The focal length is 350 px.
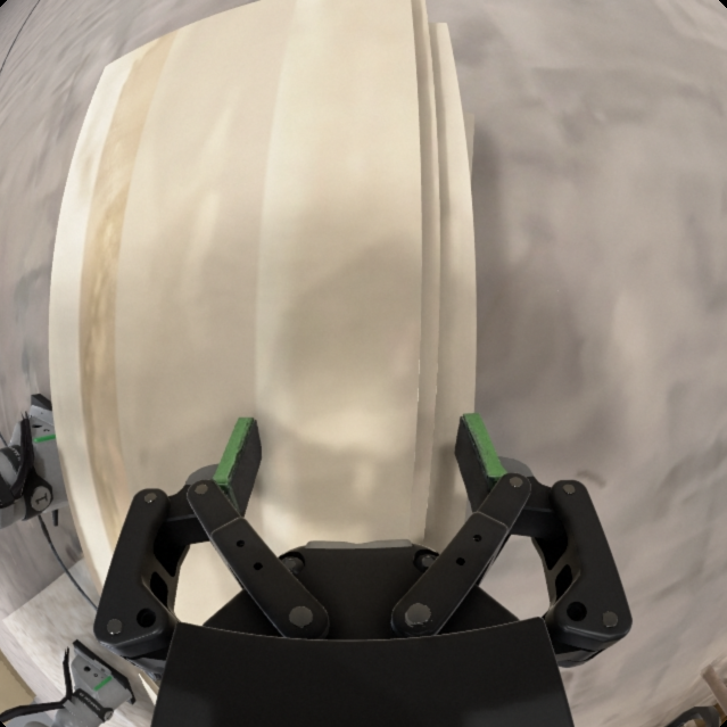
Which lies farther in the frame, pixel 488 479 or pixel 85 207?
pixel 85 207

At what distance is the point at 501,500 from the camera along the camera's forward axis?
0.10 meters

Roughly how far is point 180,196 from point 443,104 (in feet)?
0.51

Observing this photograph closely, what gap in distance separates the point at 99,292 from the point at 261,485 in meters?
0.15

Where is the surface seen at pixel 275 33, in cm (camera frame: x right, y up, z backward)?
(-5.1, 19.3, -13.6)

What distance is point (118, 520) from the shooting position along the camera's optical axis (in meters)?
0.17

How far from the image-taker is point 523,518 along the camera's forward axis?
3.98 inches

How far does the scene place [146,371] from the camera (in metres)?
0.16

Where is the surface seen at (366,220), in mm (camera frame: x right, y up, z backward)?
(1, 59, -137)

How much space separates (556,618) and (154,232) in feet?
0.74

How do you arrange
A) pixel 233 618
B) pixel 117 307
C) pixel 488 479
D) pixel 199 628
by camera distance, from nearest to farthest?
pixel 199 628 → pixel 233 618 → pixel 488 479 → pixel 117 307

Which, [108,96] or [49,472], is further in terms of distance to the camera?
[49,472]

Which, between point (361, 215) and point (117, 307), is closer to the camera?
point (361, 215)

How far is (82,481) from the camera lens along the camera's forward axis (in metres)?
0.18

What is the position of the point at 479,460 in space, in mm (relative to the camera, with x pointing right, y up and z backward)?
(42, -35, -118)

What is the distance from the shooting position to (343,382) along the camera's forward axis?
14.4cm

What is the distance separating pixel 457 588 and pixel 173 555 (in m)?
0.10

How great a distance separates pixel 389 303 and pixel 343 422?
0.173 feet

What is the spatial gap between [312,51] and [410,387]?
0.598 ft

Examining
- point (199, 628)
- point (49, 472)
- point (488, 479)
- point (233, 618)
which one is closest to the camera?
point (199, 628)

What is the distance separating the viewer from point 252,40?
138mm

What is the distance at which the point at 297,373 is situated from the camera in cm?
14.6

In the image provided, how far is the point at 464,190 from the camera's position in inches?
6.46
